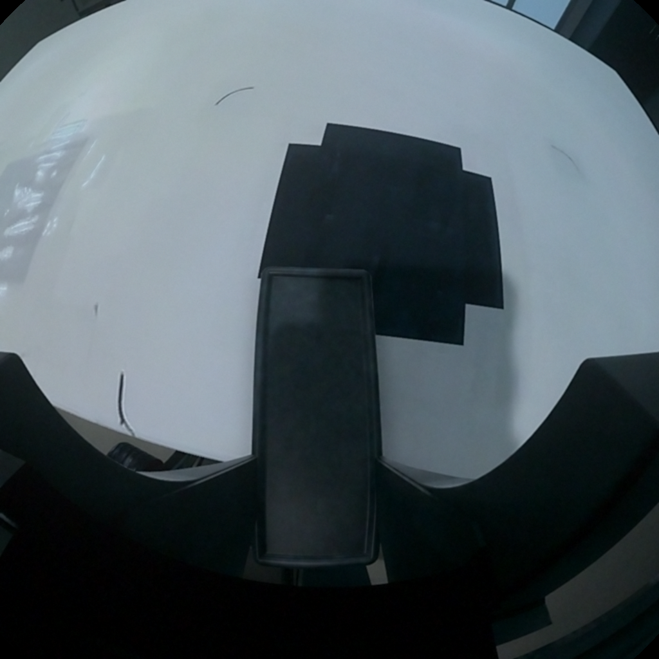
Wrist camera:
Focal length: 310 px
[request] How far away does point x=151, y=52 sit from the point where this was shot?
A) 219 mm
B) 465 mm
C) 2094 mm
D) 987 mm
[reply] A)
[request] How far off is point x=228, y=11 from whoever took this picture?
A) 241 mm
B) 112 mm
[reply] A)
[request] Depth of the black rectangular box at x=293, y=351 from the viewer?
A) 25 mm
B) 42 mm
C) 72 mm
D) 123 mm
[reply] D)
